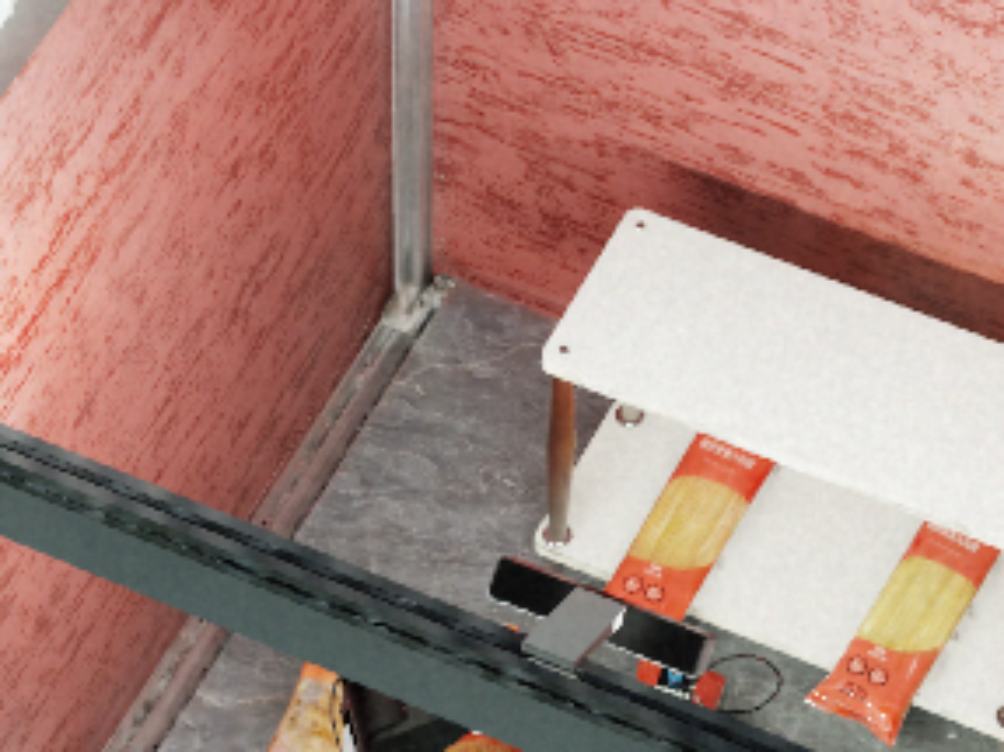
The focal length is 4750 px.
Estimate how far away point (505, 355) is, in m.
4.70
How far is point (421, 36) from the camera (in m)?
4.48
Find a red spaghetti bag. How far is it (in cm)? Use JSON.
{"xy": [904, 610], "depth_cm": 439.5}
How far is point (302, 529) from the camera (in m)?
4.57
